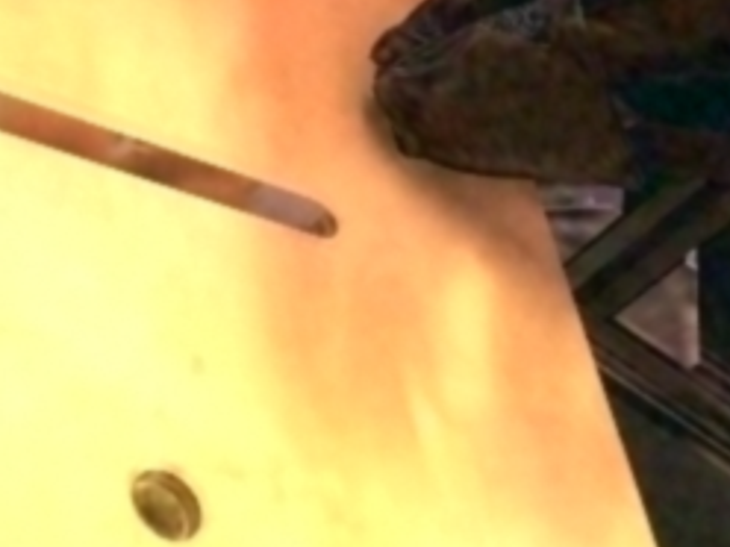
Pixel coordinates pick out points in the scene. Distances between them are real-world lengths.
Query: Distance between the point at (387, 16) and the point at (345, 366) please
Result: 8.6 cm
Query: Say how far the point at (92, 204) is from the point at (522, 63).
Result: 6.4 cm
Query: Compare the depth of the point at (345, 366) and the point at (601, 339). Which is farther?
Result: The point at (601, 339)
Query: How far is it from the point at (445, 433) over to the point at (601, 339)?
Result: 23.7 cm
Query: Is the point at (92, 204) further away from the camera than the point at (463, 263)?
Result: No
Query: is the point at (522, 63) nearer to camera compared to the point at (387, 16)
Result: Yes
